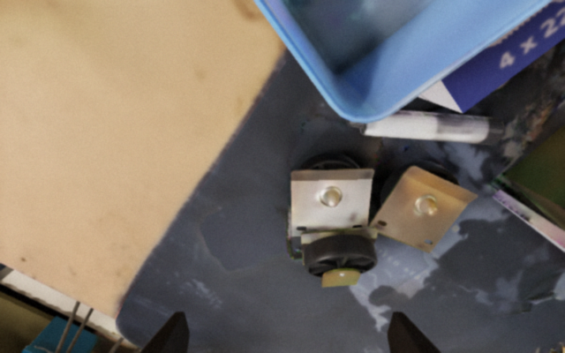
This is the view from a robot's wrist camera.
Query: How far from the camera would you say the surface at (281, 346) is (mm)? Reply in plain English.
Result: Its depth is about 280 millimetres.
Query: How far from the camera would you say the surface at (459, 315) is (mm)? Reply in plain English.
Result: Its depth is about 264 millimetres.
Query: How far from the camera would you say the surface at (448, 249) is (mm)? Reply in plain English.
Result: Its depth is about 235 millimetres.
Query: How far from the camera would you say the surface at (449, 285) is (mm)? Reply in plain English.
Result: Its depth is about 250 millimetres.
